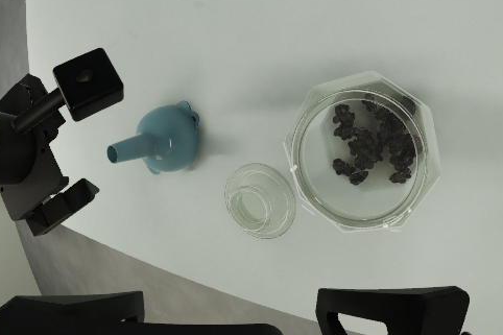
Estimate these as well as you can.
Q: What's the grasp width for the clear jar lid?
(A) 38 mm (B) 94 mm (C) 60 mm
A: B
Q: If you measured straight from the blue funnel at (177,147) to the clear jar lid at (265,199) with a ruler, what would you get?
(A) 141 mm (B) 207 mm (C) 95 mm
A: A
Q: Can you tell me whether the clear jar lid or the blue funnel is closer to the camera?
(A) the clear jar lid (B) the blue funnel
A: A
